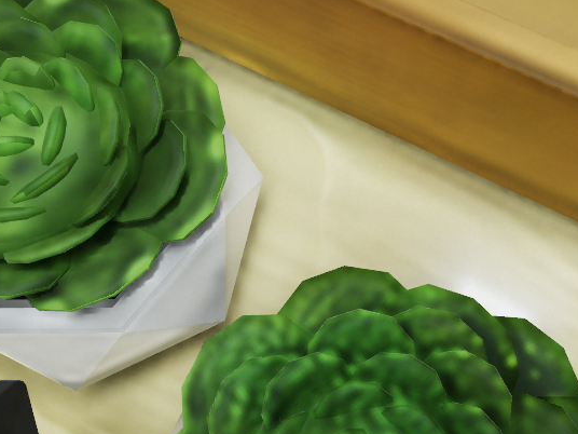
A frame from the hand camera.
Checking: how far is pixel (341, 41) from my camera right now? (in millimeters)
144 mm
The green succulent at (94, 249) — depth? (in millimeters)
127 mm
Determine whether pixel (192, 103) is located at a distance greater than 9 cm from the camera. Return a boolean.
true
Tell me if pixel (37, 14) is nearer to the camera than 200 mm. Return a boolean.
true
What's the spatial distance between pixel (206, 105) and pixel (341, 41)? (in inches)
1.2 in
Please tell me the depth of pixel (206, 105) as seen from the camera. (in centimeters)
13.2 cm
